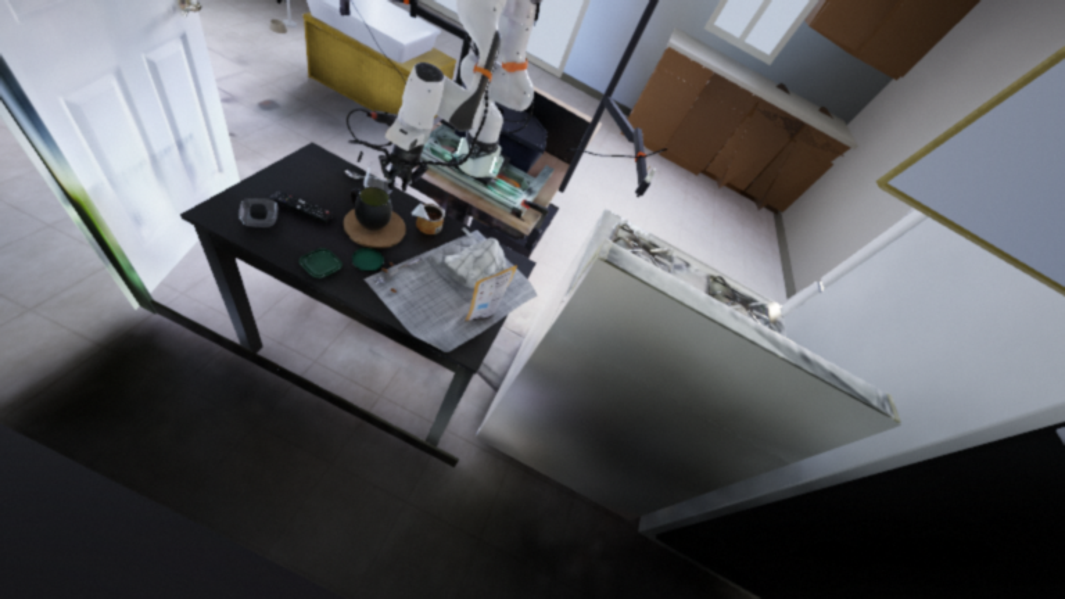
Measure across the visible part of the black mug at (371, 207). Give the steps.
True span ≈ 13.0 cm
Edges: (371, 187), (371, 229)
Apparent span = 229 - 187 = 42 px
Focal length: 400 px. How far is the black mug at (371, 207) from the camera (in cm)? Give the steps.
Distance = focal length × true span / apparent span = 400 × 13.0 / 42 = 123.8 cm
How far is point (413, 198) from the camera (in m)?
1.403
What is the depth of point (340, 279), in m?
1.109
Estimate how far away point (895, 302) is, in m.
1.102
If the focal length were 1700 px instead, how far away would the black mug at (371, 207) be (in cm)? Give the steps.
Distance = focal length × true span / apparent span = 1700 × 13.0 / 42 = 526.2 cm
